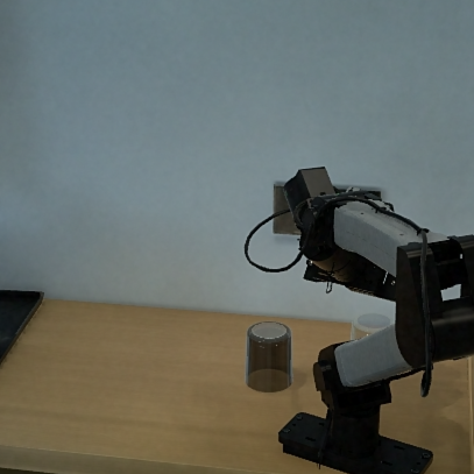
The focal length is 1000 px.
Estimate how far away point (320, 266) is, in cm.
131.1
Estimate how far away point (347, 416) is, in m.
1.277
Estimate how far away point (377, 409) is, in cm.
129.3
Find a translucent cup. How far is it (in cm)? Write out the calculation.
Location: (264, 349)
Opposite edges: (268, 321), (268, 392)
Apparent size = 392 - 321 = 71 px
True size ≈ 10.6 cm
Distance = focal length · true size / apparent size = 1000 · 10.6 / 71 = 149.3 cm
